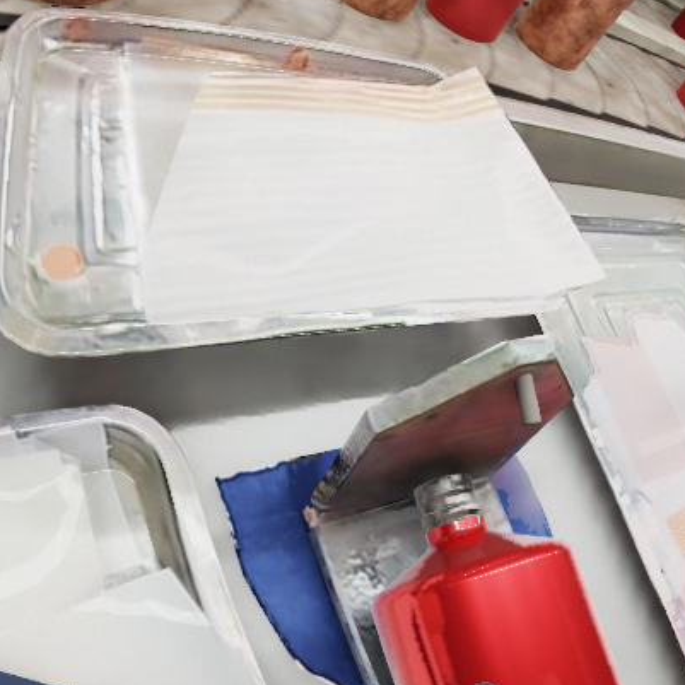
How much distance separates the camera from the spot at pixel (567, 679) (centimeters)?
17.7 cm

Which sits closer to the camera, the white striped sheet located at (451, 219) or the tray located at (76, 209), in this frame?
the tray

Can you tell me whether the spot at pixel (475, 210) or the spot at pixel (316, 313) is closer to the camera?
the spot at pixel (316, 313)

What's the distance from my viewpoint to the spot at pixel (682, 28) (centimeters)?
86.3 cm

